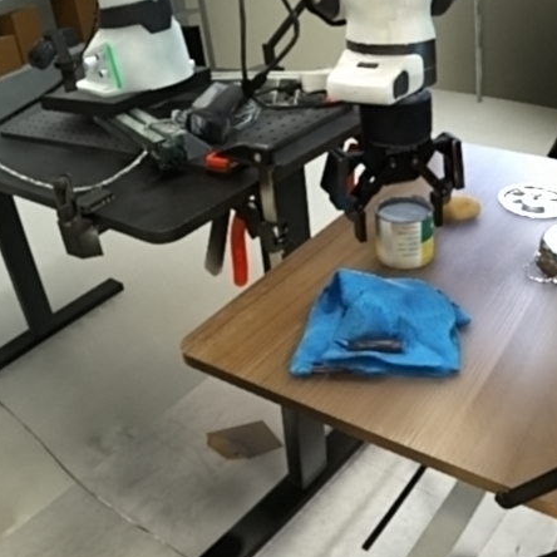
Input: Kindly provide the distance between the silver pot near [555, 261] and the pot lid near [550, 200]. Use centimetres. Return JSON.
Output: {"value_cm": 19.5}
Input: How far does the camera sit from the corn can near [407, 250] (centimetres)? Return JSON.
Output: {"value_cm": 68.8}
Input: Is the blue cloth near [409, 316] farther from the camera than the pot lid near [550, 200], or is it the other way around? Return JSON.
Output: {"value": "pot lid"}
